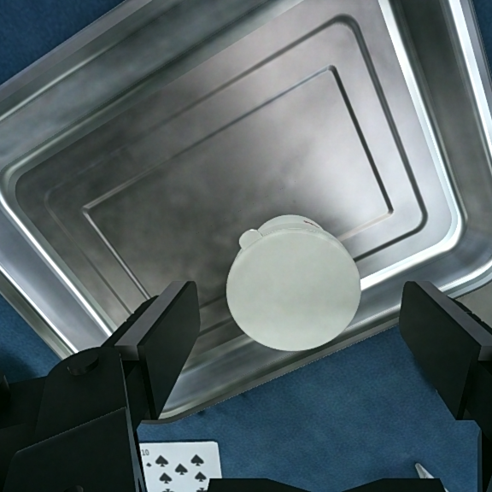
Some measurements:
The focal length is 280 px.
Prompt: Is the spot at pixel x=377, y=419 less than 7 cm away from the gripper tips or not? Answer yes or no.
Response: No.

Prompt: Is the spot at pixel x=231, y=346 less than 4 cm away from the gripper tips or not? Answer yes or no.
Response: No.

Prompt: Is the spot at pixel x=237, y=166 less than 10 cm away from the gripper tips or not? Answer yes or no.
Response: Yes.

